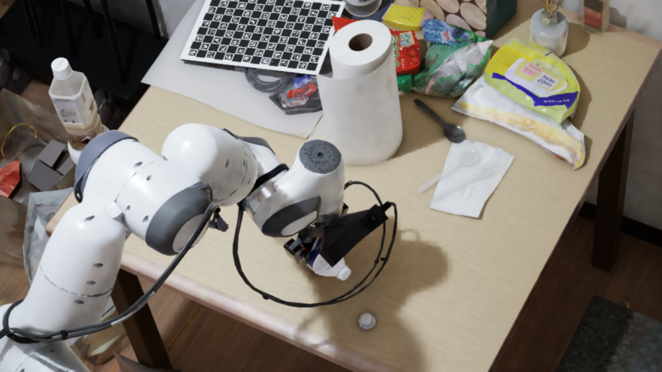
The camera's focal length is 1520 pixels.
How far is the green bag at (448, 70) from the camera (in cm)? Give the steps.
Actual size ≈ 15.1 cm
Opposite edges: (437, 96), (468, 30)
Size in the image = √((468 - 437)² + (96 - 30)²) = 73 px
Distance = focal length × actual size / size in the image = 1520 × 15.1 / 73 = 314.4 cm
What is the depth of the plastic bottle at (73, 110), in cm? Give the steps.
Actual size ≈ 7.0 cm
Opposite edges: (58, 117), (95, 101)
Size in the image = √((95 - 58)² + (117 - 101)²) = 40 px
Distance = focal length × actual size / size in the image = 1520 × 7.0 / 40 = 266.0 cm
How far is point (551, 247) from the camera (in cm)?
278.3
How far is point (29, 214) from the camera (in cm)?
345.9
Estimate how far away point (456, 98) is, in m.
2.997
